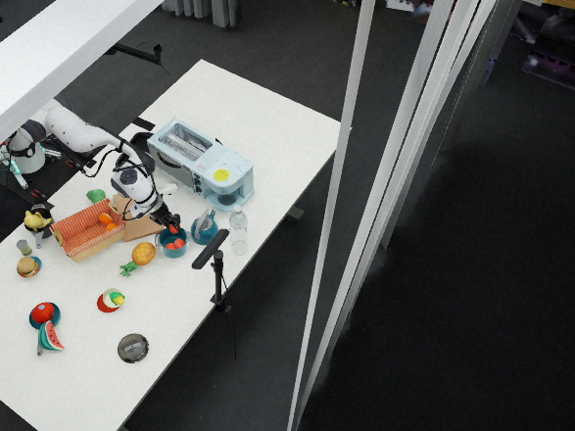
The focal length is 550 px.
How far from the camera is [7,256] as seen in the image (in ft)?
7.279

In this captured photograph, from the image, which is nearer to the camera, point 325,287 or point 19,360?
point 19,360

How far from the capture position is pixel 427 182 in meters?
3.505

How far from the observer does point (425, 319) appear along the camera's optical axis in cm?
298.2

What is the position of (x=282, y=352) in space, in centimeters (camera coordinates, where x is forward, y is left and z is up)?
(284.2, 2.6, -70.0)

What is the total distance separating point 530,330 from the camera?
2977 millimetres

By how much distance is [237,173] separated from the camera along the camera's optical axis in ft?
7.364

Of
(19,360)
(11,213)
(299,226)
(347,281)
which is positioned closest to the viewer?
(347,281)

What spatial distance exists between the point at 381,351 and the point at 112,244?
1.469 metres

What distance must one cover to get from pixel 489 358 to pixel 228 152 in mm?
1709

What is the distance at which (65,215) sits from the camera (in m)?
2.342

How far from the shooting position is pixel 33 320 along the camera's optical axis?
2065 mm

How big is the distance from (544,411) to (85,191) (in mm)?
2398

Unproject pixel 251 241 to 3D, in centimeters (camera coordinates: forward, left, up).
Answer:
(231.2, 15.2, -10.9)

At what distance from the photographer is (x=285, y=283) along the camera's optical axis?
3063 millimetres

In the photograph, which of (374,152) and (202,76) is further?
(374,152)

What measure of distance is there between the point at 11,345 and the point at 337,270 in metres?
1.727
